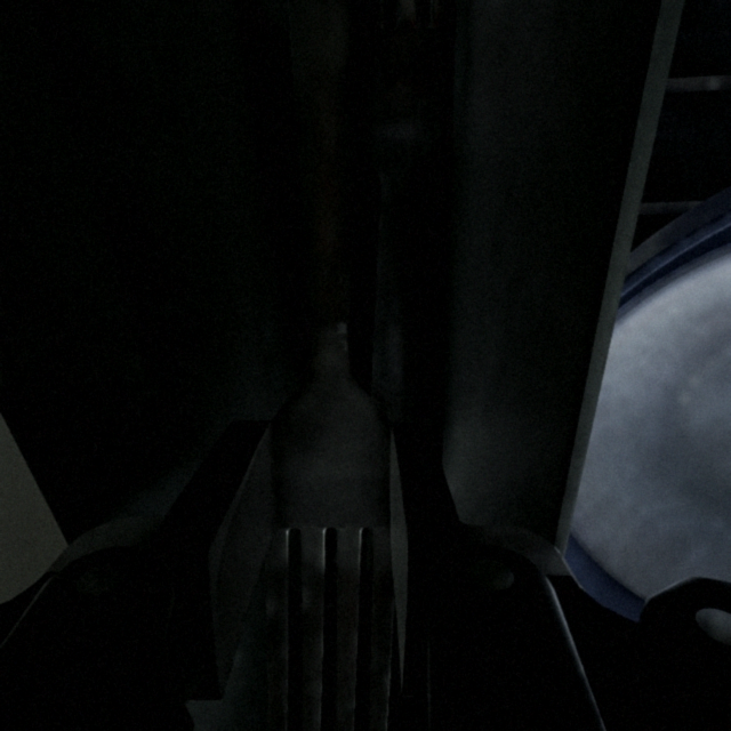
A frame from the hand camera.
Is the dish rack at (680, 86) left or right of the gripper, and by how much? Give it in mm. Answer: Right 86 mm.
Report the distance the dish rack at (680, 86) lies ahead of the fingertips along the gripper's heading. Give it in mm. Answer: Approx. 56 mm.
Gripper-frame vertical error to the dish rack at (680, 86)? Give it in mm. Answer: Up 76 mm.
